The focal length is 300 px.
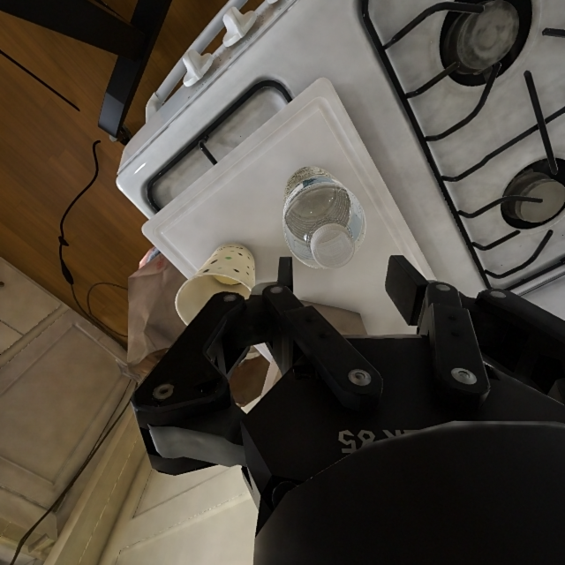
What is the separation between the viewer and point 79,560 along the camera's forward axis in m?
0.98

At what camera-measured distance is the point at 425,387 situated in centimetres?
8.0

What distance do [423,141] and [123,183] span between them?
1.296 feet

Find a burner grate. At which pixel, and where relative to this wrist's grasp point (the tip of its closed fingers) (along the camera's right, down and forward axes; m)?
[457, 7], offset (0.141, -0.263, 0.125)

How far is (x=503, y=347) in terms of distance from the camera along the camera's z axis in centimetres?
12.3

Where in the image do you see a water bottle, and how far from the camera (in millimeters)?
(309,206), 211 millimeters

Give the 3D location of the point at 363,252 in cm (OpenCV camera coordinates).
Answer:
(10.9, -4.1, 40.9)

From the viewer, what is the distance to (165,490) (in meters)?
1.07

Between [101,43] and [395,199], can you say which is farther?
[101,43]

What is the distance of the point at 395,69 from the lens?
0.36 metres

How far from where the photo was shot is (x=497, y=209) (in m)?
0.44

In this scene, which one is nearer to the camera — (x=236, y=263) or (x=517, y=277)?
(x=236, y=263)

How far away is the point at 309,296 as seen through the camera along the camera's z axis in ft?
1.46

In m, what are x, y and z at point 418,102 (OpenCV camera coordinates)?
(0.171, -0.227, 0.381)

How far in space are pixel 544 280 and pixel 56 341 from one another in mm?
1802

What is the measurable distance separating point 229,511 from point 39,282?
145.2cm

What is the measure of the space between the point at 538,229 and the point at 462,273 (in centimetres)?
12.8

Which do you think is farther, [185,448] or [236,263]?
[236,263]

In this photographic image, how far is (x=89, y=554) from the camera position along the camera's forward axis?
100.1 centimetres
